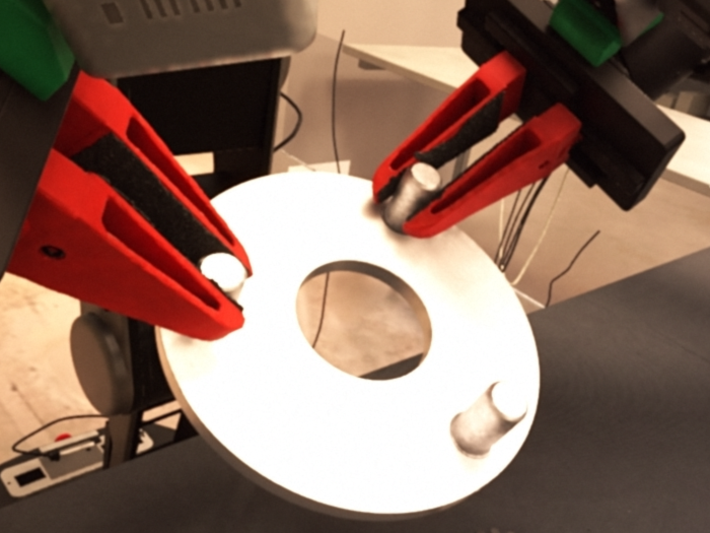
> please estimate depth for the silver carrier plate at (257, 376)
21.0 centimetres.
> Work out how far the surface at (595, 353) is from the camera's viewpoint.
51.8 centimetres.
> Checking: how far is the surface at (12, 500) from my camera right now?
103.6 centimetres.
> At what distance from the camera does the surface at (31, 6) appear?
12.2 centimetres.
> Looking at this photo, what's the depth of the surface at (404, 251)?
26.4 centimetres.
